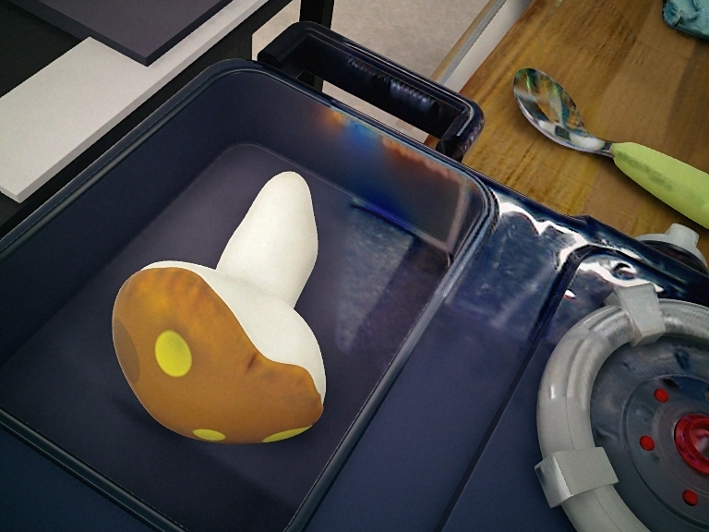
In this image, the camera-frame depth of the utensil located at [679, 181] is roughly 263 mm.
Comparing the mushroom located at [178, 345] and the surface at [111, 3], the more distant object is the surface at [111, 3].
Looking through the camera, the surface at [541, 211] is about 201 mm away.
